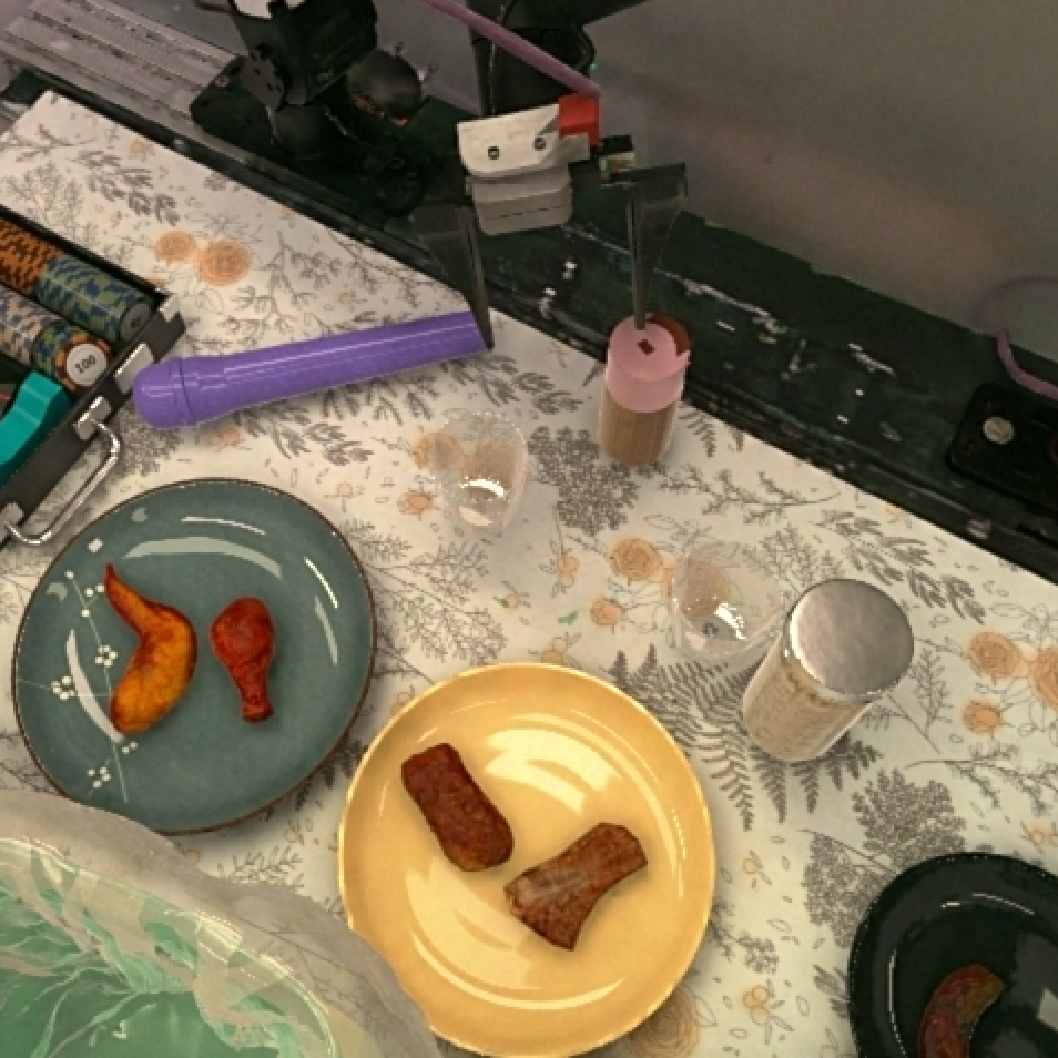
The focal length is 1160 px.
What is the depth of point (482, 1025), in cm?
59.7
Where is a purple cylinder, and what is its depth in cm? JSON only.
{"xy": [287, 369], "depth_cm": 76.4}
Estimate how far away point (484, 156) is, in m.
0.500
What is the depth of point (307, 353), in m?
0.767
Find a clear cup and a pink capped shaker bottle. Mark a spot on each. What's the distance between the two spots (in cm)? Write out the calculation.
Clear cup: at (473, 491), depth ≈ 74.6 cm
Pink capped shaker bottle: at (650, 442), depth ≈ 72.5 cm
Difference in the image plane ≈ 11.5 cm
Depth difference = 74.6 - 72.5 = 2.1 cm
Distance = sqrt(difference in the image plane^2 + depth difference^2) = sqrt(11.5^2 + 2.1^2) = 11.7 cm
